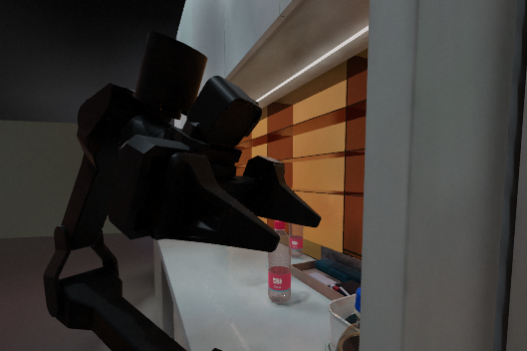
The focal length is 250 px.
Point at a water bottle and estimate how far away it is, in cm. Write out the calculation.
Position in the image: (278, 293)
Edge pixels: (279, 229), (279, 303)
Apparent size = 303 − 229 = 74 px
Actual size ≈ 19.7 cm
Distance = focal length × actual size / apparent size = 250 × 19.7 / 74 = 66.6 cm
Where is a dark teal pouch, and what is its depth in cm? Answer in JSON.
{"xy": [342, 275], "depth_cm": 79.7}
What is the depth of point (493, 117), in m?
0.103
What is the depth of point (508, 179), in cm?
10.9
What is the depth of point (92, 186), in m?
0.308
